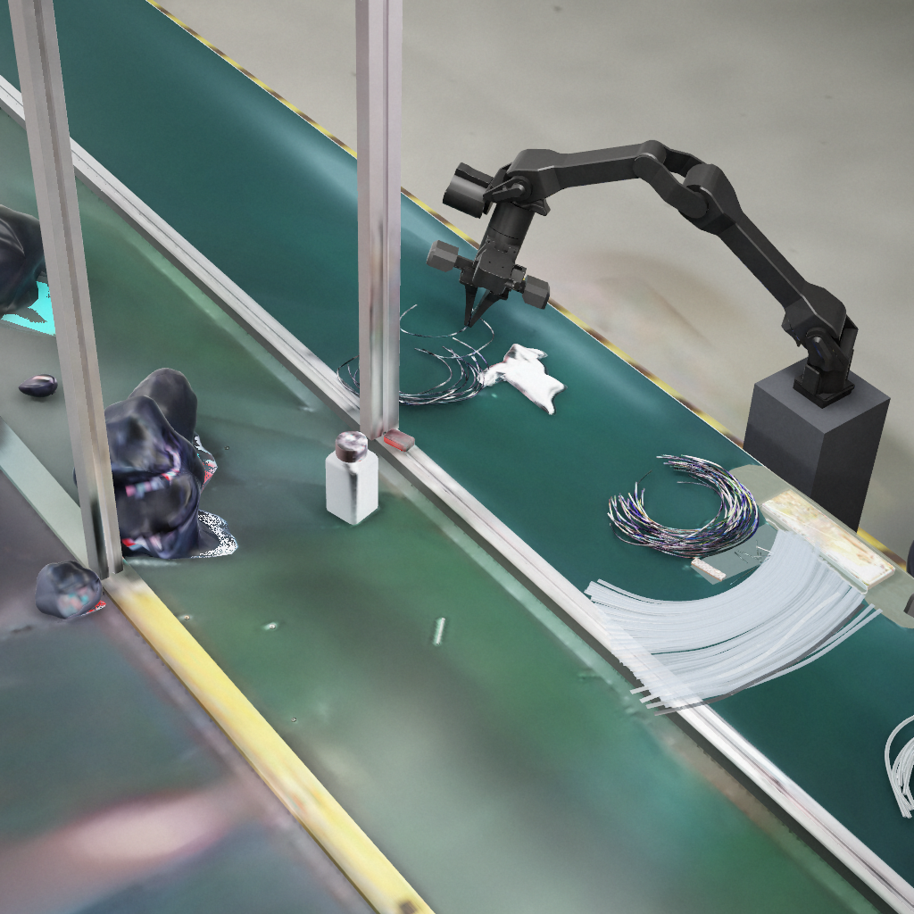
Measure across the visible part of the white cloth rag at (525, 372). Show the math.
Physical size ~ 10.5 cm
Edges: (501, 362), (564, 390)
Apparent size = sqrt((564 - 501)**2 + (390 - 362)**2) = 69 px
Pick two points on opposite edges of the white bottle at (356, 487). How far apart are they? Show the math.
Physical size ~ 6.8 cm
Edges: (326, 487), (377, 487)
Apparent size = 377 - 326 = 51 px
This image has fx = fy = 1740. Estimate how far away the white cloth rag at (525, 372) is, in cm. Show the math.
Distance = focal length * physical size / apparent size = 1740 * 10.5 / 69 = 264.8 cm
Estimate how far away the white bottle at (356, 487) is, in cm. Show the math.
Distance = focal length * physical size / apparent size = 1740 * 6.8 / 51 = 232.0 cm
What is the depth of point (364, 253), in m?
2.217
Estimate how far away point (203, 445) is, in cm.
242.4
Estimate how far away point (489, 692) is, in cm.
209.8
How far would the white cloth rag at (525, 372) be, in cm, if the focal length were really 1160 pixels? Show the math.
Distance = focal length * physical size / apparent size = 1160 * 10.5 / 69 = 176.5 cm
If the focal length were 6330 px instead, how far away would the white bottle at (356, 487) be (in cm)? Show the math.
Distance = focal length * physical size / apparent size = 6330 * 6.8 / 51 = 844.0 cm
